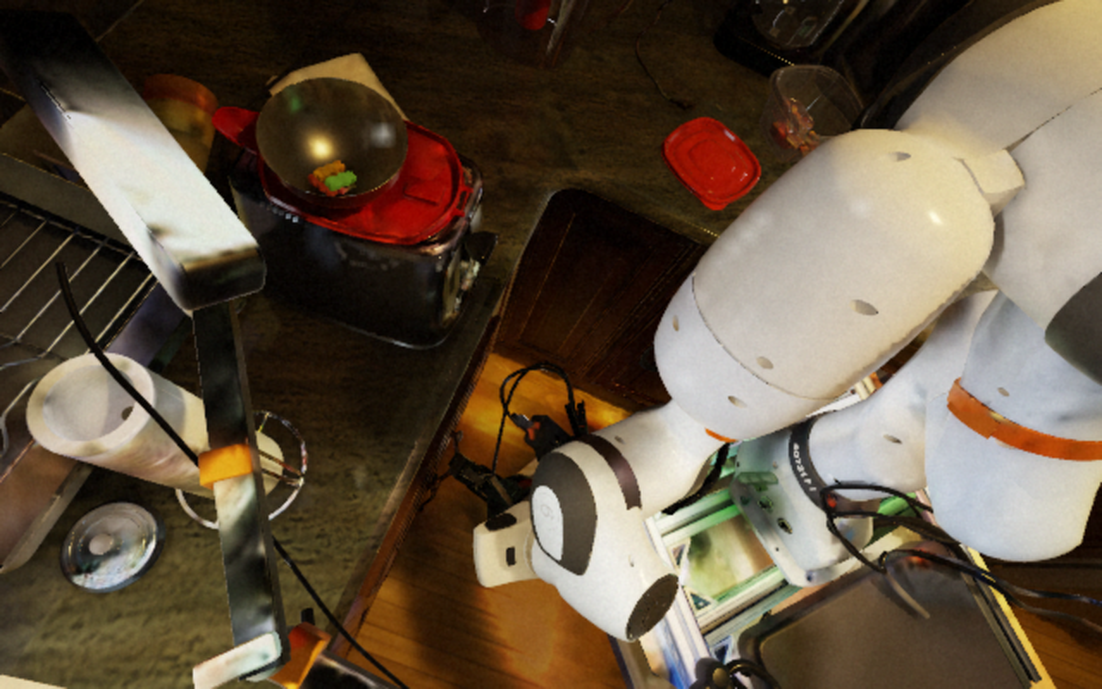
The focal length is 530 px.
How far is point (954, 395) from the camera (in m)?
0.433
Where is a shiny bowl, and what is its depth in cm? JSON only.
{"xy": [333, 116], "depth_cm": 49.9}
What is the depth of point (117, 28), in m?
0.732
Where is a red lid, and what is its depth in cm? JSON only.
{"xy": [720, 155], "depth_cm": 88.6}
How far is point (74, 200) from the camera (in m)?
0.508
